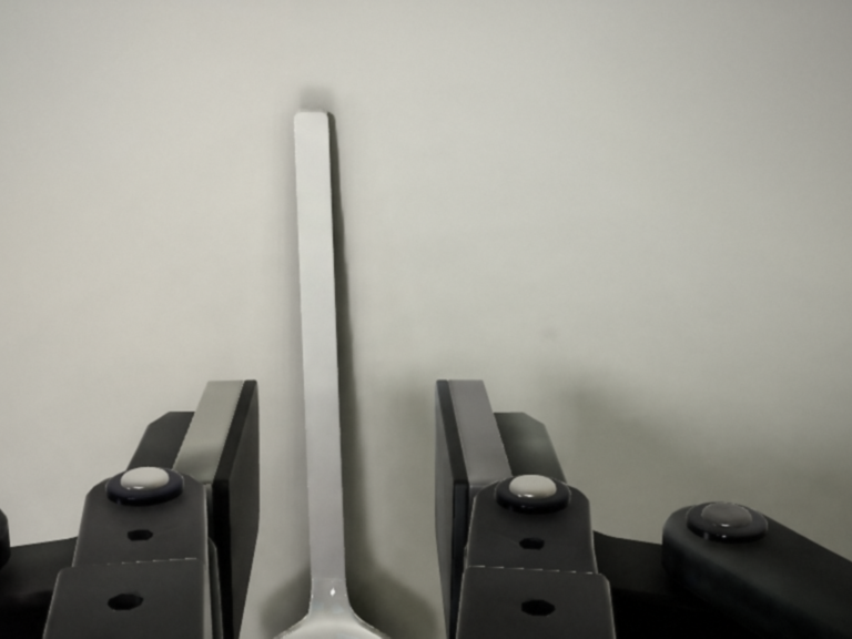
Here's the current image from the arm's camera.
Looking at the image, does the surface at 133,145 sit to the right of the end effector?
nope
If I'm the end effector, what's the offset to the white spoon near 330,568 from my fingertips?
The displacement from the fingertips to the white spoon near 330,568 in the end-effector frame is 0.5 cm to the left, 5.0 cm down and 6.3 cm forward.
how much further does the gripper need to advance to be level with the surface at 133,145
Ignoring sideways offset, the surface at 133,145 is ahead of the fingertips along the gripper's pointing direction by 4.8 cm.
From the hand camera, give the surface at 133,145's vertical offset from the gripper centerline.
The TCP, moving up or down in the tool frame to center on the surface at 133,145, needs to go 3.3 cm up.
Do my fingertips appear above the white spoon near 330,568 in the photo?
Yep.
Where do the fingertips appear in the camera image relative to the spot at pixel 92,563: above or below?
In the camera image, the fingertips are above the spot at pixel 92,563.
